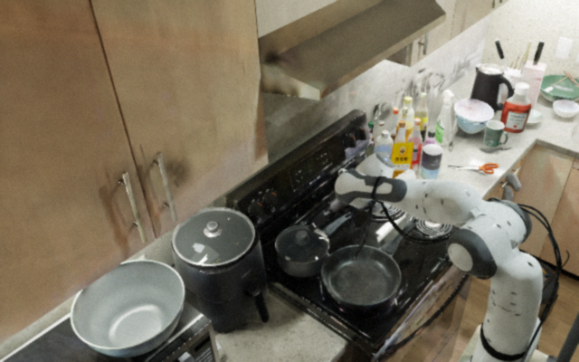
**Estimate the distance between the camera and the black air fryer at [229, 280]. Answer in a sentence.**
It's about 1.64 meters away.

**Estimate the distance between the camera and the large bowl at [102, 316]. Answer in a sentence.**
It's about 1.46 meters away.

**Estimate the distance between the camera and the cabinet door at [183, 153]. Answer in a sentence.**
It's about 1.26 meters away.

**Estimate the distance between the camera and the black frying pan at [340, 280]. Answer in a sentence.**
It's about 1.85 meters away.

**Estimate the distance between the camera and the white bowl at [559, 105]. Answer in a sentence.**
It's about 2.79 meters away.

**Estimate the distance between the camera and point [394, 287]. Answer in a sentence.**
It's about 1.79 meters away.

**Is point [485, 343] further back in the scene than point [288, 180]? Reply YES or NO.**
NO

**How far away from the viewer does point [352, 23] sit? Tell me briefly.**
1.55 meters or so.

